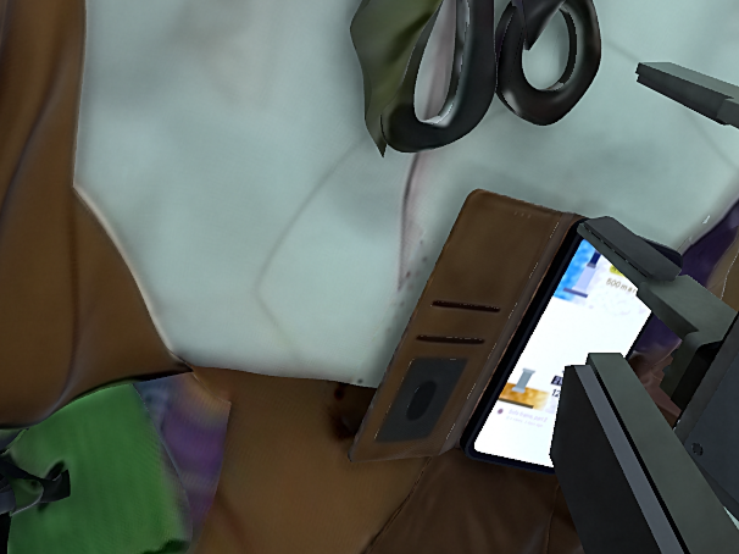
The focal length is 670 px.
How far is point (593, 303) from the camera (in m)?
0.389
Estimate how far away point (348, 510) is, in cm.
36.5
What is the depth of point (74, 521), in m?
0.302
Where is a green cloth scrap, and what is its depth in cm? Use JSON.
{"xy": [114, 519], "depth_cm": 30.7}
